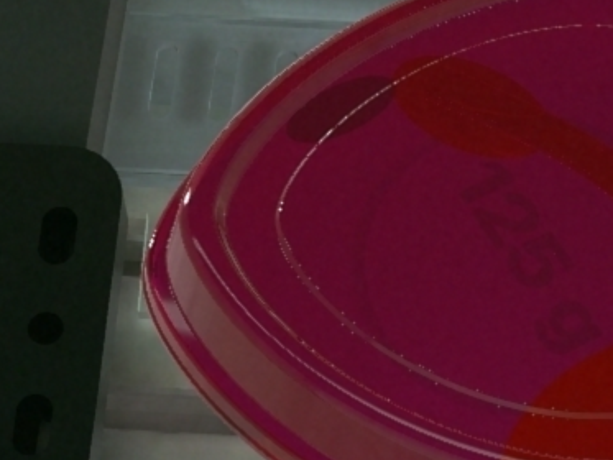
> the depth at the spot at pixel <40, 327>? Give it in mm. Leave out the unit.
582
> What's the depth to the spot at pixel <53, 278>? Give it in mm. Leave out the unit.
582
> Can you measure the spot at pixel <40, 327> to the spot at pixel <130, 225>? Give it in mm. Leave out the unit.
41
